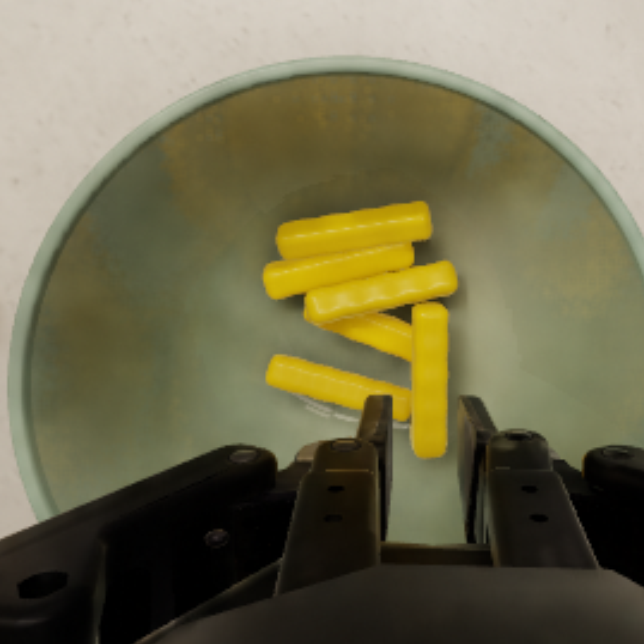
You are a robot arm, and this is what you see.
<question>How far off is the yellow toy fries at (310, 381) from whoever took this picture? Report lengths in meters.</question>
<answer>Roughly 0.242 metres.</answer>
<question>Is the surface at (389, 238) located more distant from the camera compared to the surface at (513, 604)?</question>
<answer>Yes</answer>
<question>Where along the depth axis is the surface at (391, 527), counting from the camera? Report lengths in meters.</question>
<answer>0.235 metres, roughly.</answer>
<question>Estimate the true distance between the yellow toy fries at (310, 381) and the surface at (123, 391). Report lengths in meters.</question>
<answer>They're about 0.061 metres apart.</answer>
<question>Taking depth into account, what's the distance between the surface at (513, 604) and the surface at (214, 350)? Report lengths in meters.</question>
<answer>It comes to 0.211 metres.</answer>
